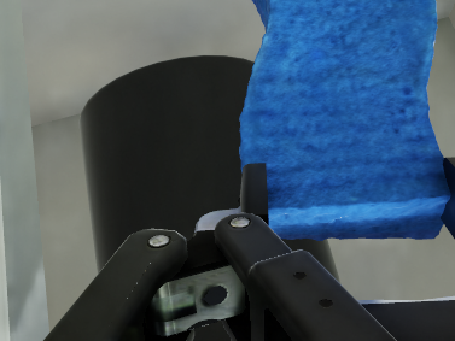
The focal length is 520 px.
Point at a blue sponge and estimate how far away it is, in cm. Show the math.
Position in the image: (354, 17)
Endpoints: (246, 96), (427, 92)
Span in pixels = √((427 − 246)² + (96 − 92)²) = 181 px
Actual span ≈ 6.2 cm
Distance from the camera = focal length × actual span / span in pixels = 520 × 6.2 / 181 = 17.8 cm
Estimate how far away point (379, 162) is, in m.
0.167
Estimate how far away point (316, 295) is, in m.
0.087
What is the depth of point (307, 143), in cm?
17.1
